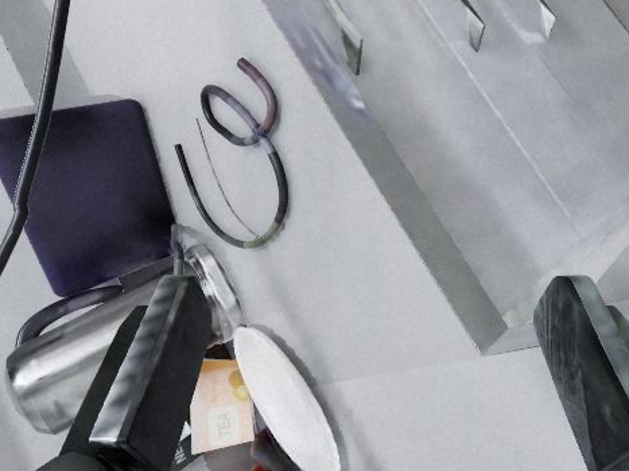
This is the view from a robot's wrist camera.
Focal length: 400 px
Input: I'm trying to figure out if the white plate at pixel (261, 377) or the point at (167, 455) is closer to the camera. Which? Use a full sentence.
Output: Depth-wise, of the white plate at pixel (261, 377) and the point at (167, 455), the nearer is the point at (167, 455).
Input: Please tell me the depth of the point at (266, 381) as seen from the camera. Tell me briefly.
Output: The depth of the point at (266, 381) is 0.64 m.
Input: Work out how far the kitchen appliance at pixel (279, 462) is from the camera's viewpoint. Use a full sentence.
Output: The distance between the lens and the kitchen appliance at pixel (279, 462) is 0.63 m.
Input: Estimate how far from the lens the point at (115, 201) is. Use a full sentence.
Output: The range from the camera to the point at (115, 201) is 0.64 m.
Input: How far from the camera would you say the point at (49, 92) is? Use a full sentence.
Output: Relative to the camera, the point at (49, 92) sits at a depth of 0.18 m.
